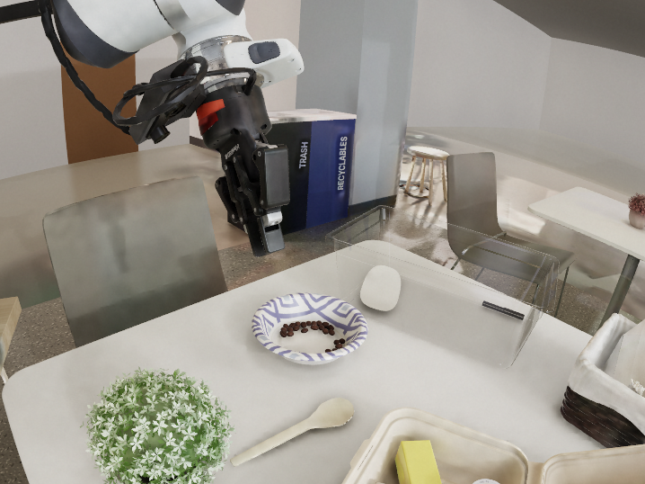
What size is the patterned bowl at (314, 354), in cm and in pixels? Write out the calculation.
Physical size ≈ 14.7 cm
Edges: (251, 322), (367, 334)
Apparent size = √((367 − 251)² + (334 − 322)²) = 117 px
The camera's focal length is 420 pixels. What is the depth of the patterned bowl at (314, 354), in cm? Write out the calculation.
Depth = focal length × physical size ÷ apparent size = 420 × 14.7 ÷ 117 = 52.8 cm
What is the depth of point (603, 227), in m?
1.118
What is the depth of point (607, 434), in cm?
37.8
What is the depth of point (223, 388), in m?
0.477
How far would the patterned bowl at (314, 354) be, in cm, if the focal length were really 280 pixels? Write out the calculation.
Depth = focal length × physical size ÷ apparent size = 280 × 14.7 ÷ 117 = 35.2 cm
